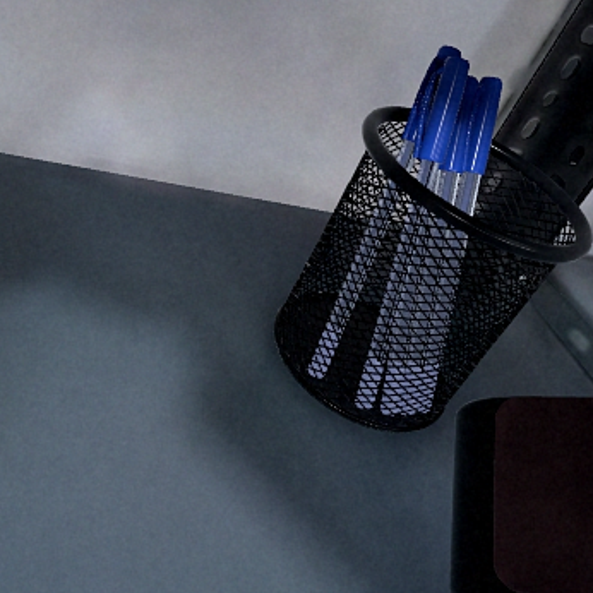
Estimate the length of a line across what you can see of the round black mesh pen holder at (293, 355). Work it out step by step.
Actual size ~ 13.0 cm
Opposite edges: (367, 428), (496, 141)
Size in the image = sqrt((496 - 367)**2 + (428 - 141)**2) = 315 px
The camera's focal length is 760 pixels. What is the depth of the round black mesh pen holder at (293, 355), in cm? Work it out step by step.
Distance = focal length * actual size / size in the image = 760 * 13.0 / 315 = 31.4 cm
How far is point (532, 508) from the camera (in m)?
0.08
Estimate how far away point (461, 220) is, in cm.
24.1
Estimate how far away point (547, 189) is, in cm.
30.3
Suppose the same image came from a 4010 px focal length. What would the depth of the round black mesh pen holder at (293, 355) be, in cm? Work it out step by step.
Distance = focal length * actual size / size in the image = 4010 * 13.0 / 315 = 165.5 cm
